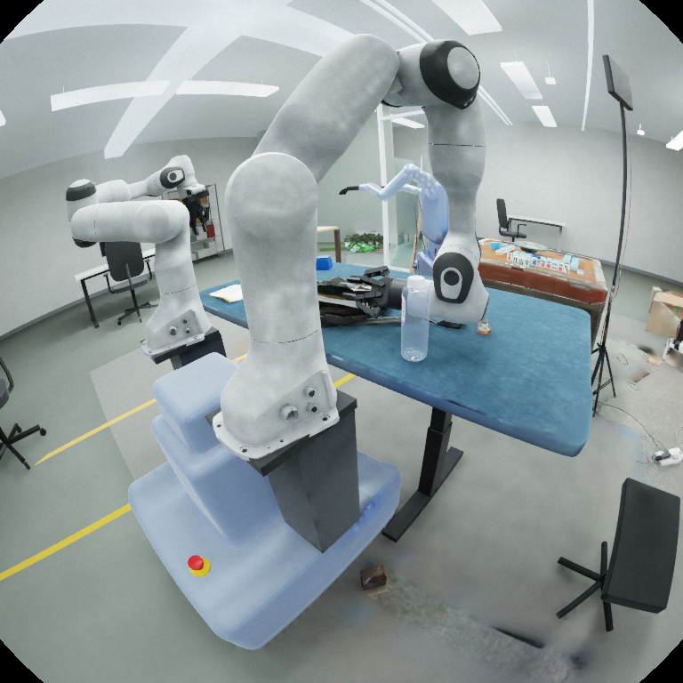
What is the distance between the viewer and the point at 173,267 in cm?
71.2

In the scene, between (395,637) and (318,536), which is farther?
(395,637)

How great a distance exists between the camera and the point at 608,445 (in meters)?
1.185

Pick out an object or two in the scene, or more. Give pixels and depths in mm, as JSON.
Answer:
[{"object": "clear water bottle", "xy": [411, 299], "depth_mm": 581}, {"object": "small brown box", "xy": [375, 581], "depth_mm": 797}]

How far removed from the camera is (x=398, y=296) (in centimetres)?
69.4

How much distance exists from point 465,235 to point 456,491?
1046 mm

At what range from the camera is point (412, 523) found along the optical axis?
104.9 centimetres

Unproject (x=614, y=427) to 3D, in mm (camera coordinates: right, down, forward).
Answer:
(1589, 500, 1282)

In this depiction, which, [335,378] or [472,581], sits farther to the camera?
[335,378]

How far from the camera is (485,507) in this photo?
3.496 feet

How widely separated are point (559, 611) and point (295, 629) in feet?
2.881

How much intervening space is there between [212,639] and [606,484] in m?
1.743

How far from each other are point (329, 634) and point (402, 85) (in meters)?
1.354

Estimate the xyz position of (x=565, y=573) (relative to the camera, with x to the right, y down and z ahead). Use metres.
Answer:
(0.818, 0.847, 0.705)

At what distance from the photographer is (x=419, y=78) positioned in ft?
1.055

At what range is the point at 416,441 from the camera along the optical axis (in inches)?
57.70

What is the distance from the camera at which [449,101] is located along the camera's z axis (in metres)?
0.345

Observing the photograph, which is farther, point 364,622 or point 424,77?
point 364,622
